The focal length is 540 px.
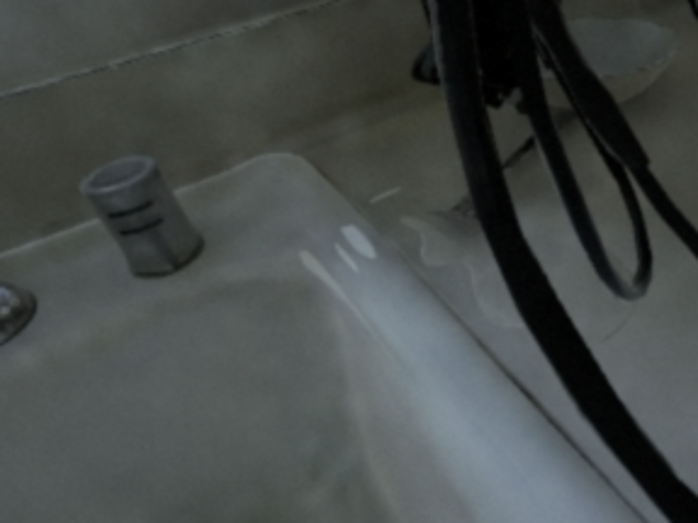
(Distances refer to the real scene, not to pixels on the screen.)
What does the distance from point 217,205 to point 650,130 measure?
306 millimetres

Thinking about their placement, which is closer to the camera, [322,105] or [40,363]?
[40,363]

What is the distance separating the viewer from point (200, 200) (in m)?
0.400

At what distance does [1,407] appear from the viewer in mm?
313

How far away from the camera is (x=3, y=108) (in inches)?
15.87

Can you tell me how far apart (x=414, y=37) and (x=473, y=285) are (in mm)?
278

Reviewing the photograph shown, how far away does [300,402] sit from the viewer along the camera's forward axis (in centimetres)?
36.9

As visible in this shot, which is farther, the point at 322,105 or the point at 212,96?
the point at 322,105

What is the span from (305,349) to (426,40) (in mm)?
293

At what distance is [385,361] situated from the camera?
23.3cm

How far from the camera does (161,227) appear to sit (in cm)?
32.8

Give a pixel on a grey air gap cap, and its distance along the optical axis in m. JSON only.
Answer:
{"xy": [144, 193], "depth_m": 0.317}

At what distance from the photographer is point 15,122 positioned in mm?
409

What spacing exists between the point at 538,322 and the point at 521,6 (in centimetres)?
5.4

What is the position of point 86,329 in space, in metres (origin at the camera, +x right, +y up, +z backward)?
(-0.133, -0.039, -0.320)

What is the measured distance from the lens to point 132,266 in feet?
1.125

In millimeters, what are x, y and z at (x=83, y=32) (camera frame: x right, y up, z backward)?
(-162, 145, -408)
